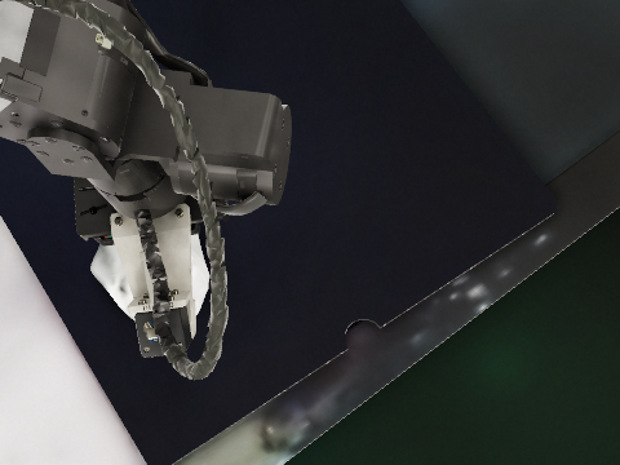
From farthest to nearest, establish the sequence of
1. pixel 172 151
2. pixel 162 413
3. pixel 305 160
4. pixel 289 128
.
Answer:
pixel 305 160, pixel 162 413, pixel 289 128, pixel 172 151

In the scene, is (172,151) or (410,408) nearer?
(172,151)

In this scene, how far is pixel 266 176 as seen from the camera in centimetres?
52.9

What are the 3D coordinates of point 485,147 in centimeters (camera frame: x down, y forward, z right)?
(-6.9, 80.0, 14.2)

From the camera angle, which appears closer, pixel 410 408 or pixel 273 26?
pixel 410 408

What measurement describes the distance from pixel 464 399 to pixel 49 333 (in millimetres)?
329

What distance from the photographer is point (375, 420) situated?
2.508 ft

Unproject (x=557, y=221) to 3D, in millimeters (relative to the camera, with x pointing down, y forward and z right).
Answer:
(-9, 787, 197)

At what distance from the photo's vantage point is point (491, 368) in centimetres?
77.4

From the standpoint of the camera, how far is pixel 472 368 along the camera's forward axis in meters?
0.775

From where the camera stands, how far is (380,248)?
778 mm

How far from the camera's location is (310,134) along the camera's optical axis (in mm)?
807

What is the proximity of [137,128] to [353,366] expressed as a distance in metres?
0.313

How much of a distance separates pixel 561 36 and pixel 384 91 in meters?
0.160

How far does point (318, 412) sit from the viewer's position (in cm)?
74.7

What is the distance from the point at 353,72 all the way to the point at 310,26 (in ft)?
0.186

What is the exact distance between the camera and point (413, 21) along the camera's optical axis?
83.5 centimetres
